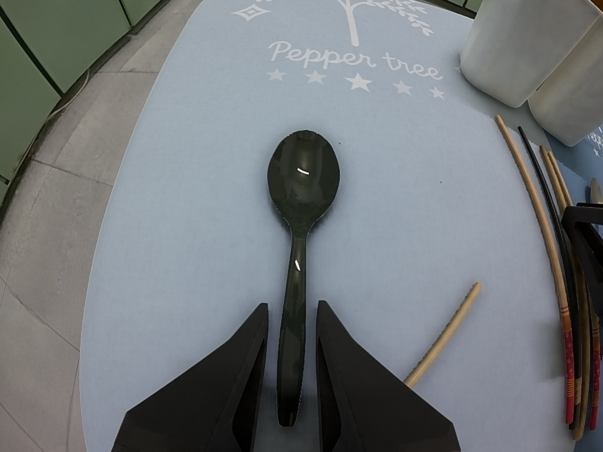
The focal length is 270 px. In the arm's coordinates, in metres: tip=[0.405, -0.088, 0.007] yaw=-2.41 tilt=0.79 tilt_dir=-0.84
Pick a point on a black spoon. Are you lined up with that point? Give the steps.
Black spoon: at (296, 169)
Going straight down, the gripper lands at: (292, 312)
Offset right in the picture ~ -0.001 m
Offset up in the picture ~ 0.069 m
Picture right, in the arm's axes = (cos(yaw), sin(yaw)) = (cos(-2.41), sin(-2.41)) = (-0.744, -0.668)
Picture up, in the arm's axes = (-sin(yaw), cos(yaw)) = (0.668, -0.744)
Move = offset right * picture right + offset up * picture up = -0.001 * (-0.744, -0.668) + 0.069 * (0.668, -0.744) = (0.047, -0.051) m
Goal = tip + move = (0.405, -0.088) + (0.047, -0.051) = (0.452, -0.139) m
Length of the move = sqrt(0.047**2 + (-0.051)**2) = 0.069 m
Lined up (within 0.02 m)? 0.069 >= 0.02, so no
